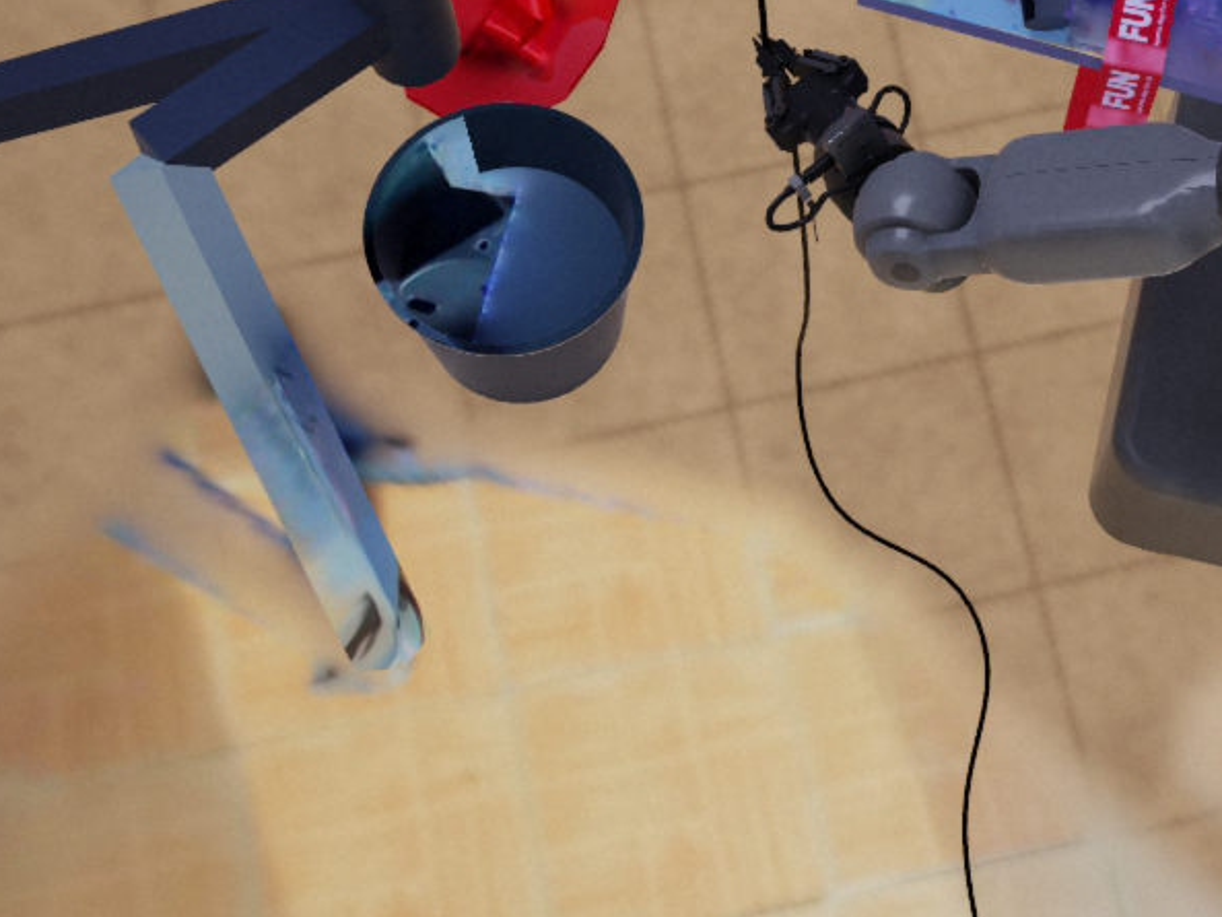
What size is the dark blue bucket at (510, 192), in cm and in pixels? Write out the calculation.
Physical span ~ 32.8 cm
Edge pixels: (417, 131), (613, 352)
Span in the image = sqrt((613 - 417)**2 + (352 - 131)**2) = 295 px
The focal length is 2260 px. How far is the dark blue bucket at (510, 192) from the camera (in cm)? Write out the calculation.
Depth = focal length * physical span / span in the image = 2260 * 32.8 / 295 = 251.3 cm
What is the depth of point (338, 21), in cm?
223.7
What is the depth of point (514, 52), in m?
2.71
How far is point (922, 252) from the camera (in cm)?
166.8
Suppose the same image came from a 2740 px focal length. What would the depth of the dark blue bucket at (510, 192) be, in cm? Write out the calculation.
Depth = focal length * physical span / span in the image = 2740 * 32.8 / 295 = 304.7 cm
